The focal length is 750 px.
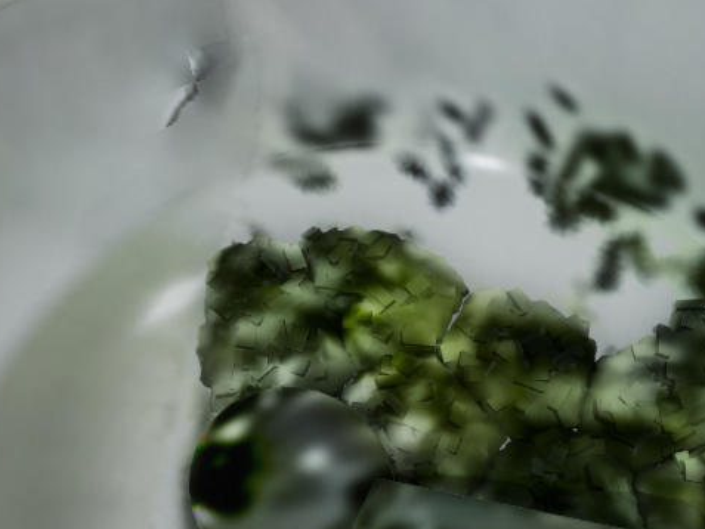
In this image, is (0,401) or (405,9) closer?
(0,401)

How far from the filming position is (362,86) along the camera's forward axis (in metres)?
0.161

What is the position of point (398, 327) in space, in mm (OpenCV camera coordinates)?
(9, 12, 146)

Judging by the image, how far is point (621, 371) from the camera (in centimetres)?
13.7

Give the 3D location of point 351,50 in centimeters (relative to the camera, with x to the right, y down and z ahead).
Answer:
(0.0, -4.4, 15.7)

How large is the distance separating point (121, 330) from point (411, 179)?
0.220ft

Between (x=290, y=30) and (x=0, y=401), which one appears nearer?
(x=0, y=401)

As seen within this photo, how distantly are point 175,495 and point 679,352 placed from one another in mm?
93

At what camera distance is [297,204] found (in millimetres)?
161

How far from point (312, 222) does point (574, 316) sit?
0.057m

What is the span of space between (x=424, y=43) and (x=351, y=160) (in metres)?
0.029

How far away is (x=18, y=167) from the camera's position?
0.443ft

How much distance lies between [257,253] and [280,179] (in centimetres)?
2.1

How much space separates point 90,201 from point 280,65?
0.153 feet

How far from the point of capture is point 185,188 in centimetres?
15.5

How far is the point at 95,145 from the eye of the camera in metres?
0.144

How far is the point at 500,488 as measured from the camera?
0.125 m

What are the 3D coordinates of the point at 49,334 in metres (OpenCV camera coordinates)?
(-0.054, 0.013, 0.137)

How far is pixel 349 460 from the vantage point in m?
0.125

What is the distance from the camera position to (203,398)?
0.463ft
